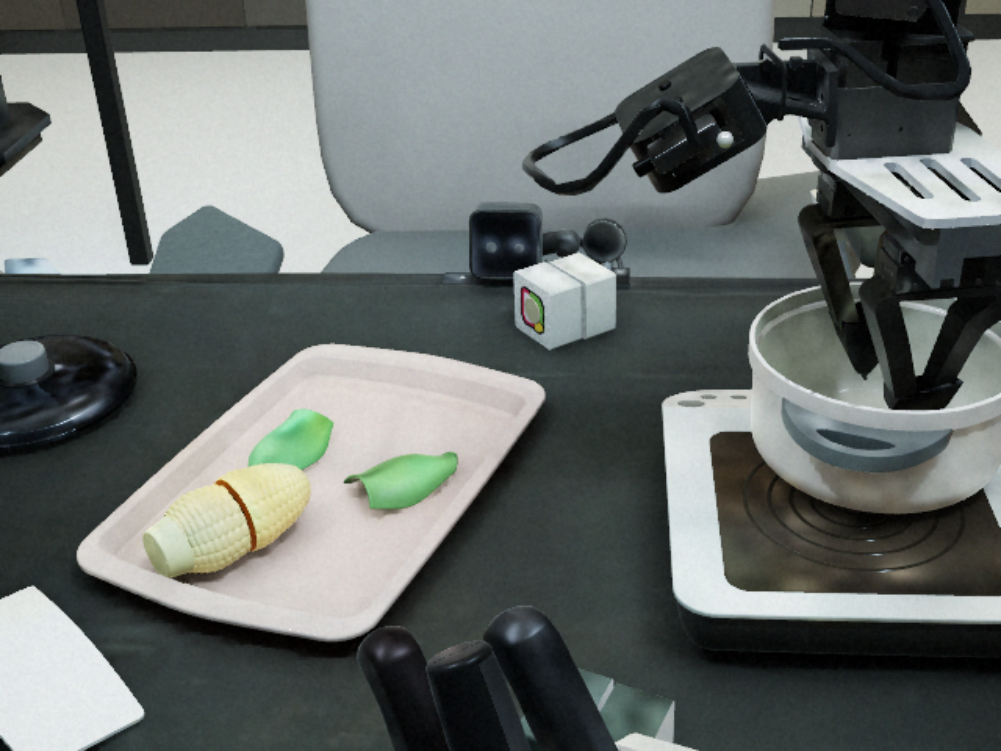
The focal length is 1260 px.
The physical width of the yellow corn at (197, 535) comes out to 4.5 cm.
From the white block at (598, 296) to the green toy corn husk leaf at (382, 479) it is 19.4 cm.
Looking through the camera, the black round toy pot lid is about 66.4 cm away.
